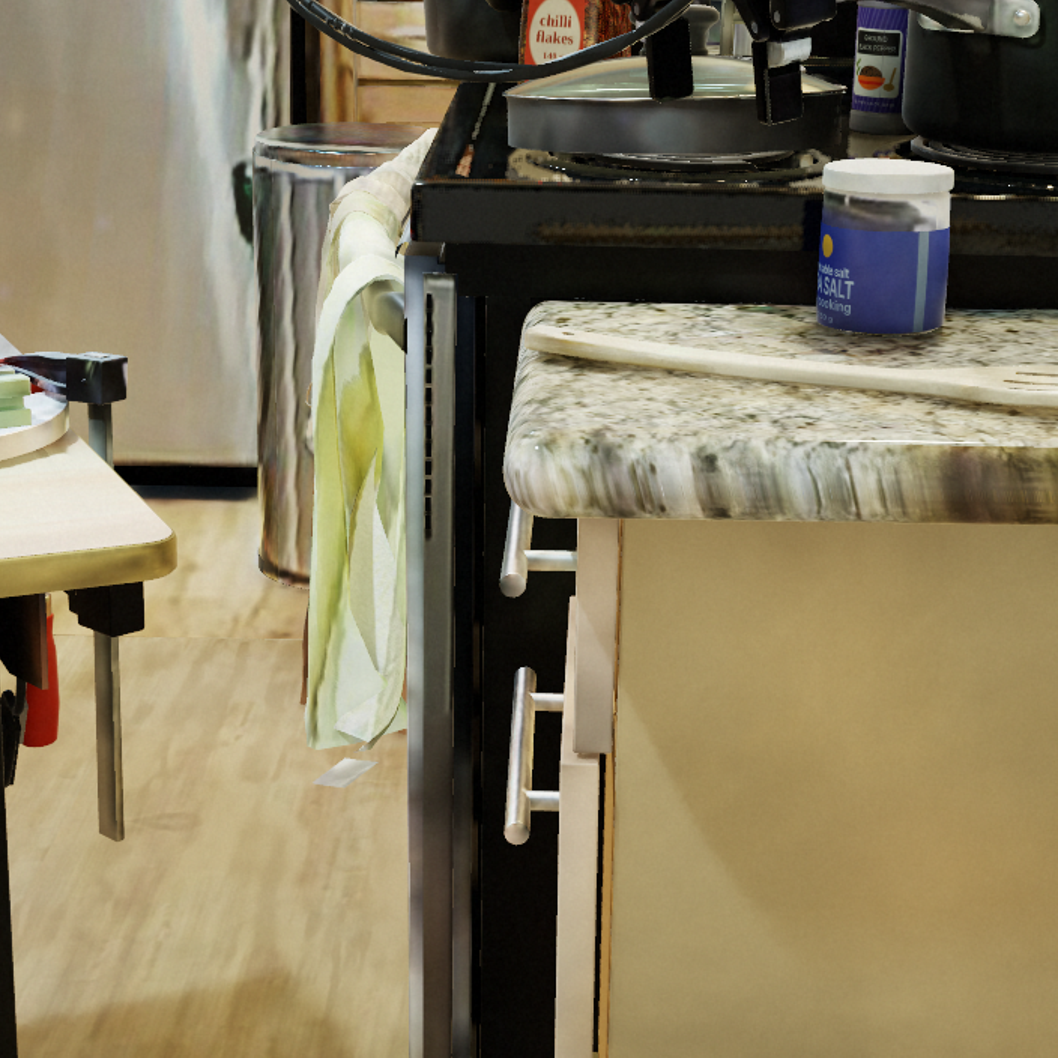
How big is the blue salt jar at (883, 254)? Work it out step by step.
Real size: about 7.1 cm
Edge pixels: (880, 334), (886, 194)
Size in pixels = sqrt((886 - 880)^2 + (334 - 194)^2) = 140 px
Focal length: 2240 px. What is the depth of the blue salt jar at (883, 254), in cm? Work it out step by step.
Depth = focal length * real size / size in pixels = 2240 * 7.1 / 140 = 113.6 cm
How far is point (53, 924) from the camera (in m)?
2.305
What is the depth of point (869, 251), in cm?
112.4
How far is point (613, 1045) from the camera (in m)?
1.074
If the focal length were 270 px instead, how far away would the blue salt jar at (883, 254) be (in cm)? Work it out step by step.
Depth = focal length * real size / size in pixels = 270 * 7.1 / 140 = 13.7 cm
